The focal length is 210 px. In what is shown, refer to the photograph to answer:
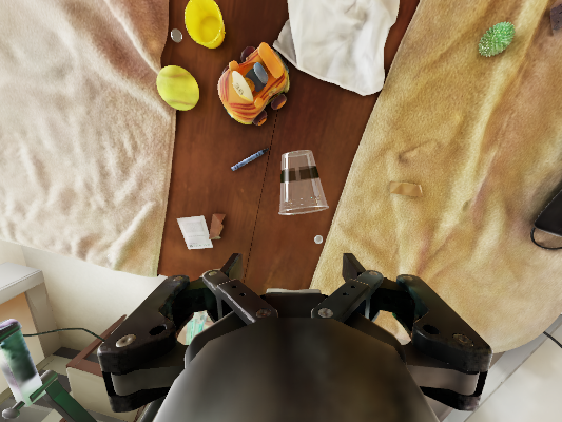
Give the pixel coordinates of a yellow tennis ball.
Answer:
(176, 80)

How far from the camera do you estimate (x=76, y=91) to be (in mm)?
424

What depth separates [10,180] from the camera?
50.5 cm

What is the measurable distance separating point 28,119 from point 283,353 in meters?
0.687

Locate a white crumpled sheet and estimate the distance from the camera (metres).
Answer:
(326, 32), 0.350 metres

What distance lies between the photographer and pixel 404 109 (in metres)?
0.362

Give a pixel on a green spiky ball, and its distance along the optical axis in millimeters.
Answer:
(488, 41), 308 millimeters

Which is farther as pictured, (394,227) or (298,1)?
(394,227)

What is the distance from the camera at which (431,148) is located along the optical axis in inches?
14.72

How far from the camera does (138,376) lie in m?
0.074

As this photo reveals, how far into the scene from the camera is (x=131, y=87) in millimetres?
404

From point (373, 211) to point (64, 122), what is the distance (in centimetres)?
64.8

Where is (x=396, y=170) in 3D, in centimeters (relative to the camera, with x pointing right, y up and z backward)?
(23.1, 7.7, -39.5)

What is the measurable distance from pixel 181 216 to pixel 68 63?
32.9cm

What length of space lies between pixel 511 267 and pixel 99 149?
0.911m

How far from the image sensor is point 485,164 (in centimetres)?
36.3

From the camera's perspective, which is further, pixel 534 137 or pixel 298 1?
pixel 534 137

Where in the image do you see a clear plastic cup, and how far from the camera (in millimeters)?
(297,191), 357 millimeters

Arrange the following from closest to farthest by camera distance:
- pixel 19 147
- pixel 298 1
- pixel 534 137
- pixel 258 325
pixel 258 325
pixel 298 1
pixel 534 137
pixel 19 147

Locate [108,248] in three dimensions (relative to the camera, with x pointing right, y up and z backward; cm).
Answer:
(-41.6, -9.6, -52.2)

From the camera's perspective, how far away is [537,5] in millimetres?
296

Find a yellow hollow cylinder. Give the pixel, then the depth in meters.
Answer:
[207, 14], 0.370 meters
